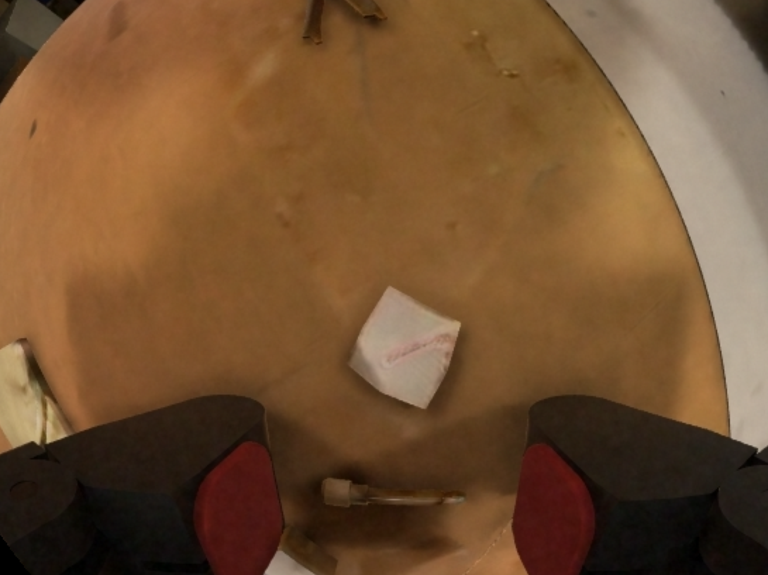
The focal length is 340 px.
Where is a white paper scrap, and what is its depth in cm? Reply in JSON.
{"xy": [388, 341], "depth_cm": 8.5}
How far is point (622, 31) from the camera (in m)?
0.088
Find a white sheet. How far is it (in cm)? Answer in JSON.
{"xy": [671, 30], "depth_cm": 8.9}
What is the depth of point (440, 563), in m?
0.084
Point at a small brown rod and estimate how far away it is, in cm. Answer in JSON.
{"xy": [360, 495], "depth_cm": 7.8}
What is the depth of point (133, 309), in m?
0.086
